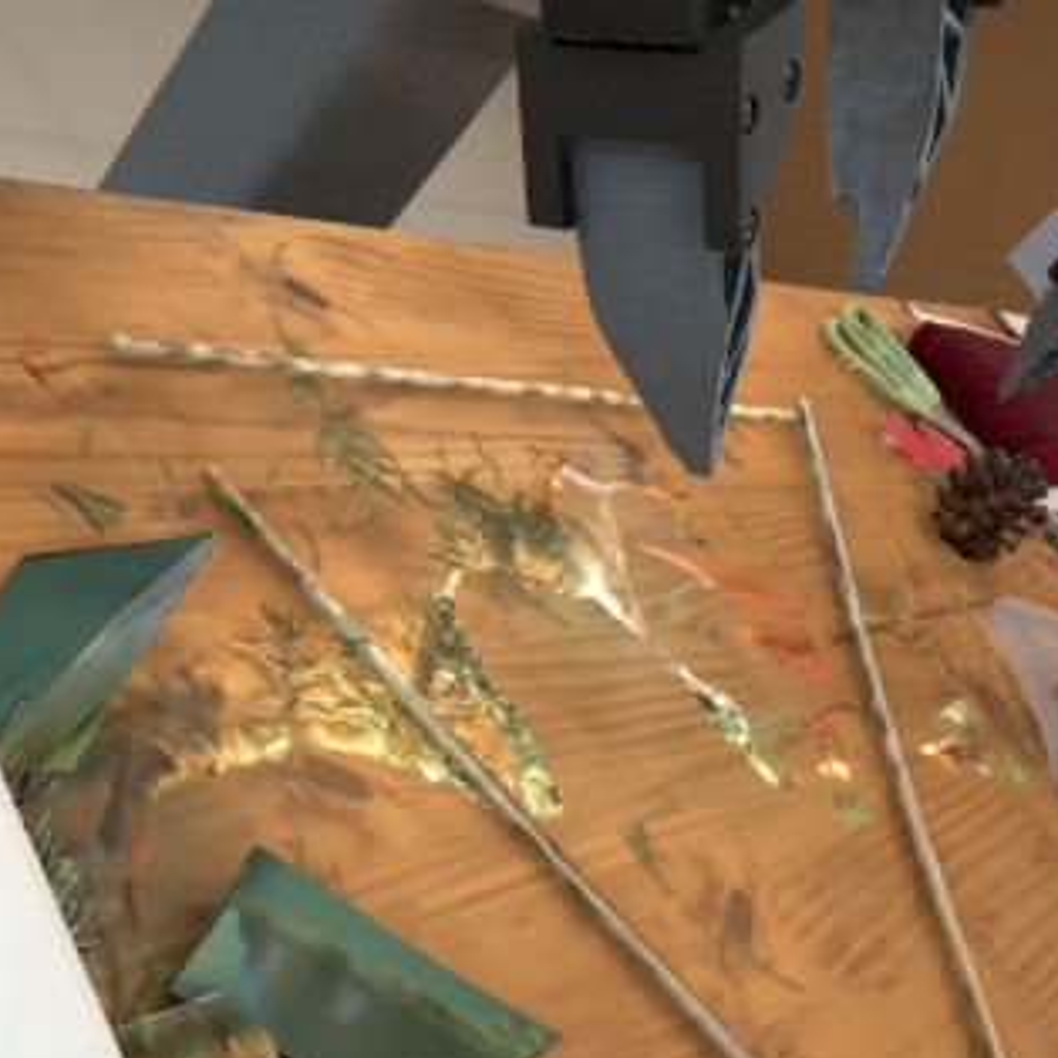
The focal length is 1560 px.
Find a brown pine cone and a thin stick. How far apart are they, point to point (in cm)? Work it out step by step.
Brown pine cone: pixel (978, 530), depth ≈ 79.6 cm
Thin stick: pixel (473, 769), depth ≈ 46.2 cm
Difference across the image ≈ 29.4 cm
Depth difference = 79.6 − 46.2 = 33.4 cm
Total distance = √(difference across the image² + depth difference²) = √(29.4² + 33.4²) = 44.5 cm
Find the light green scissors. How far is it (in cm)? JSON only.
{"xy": [901, 379], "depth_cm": 91.2}
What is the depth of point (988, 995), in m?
0.553
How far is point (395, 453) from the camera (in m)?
0.561
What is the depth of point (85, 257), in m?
0.529
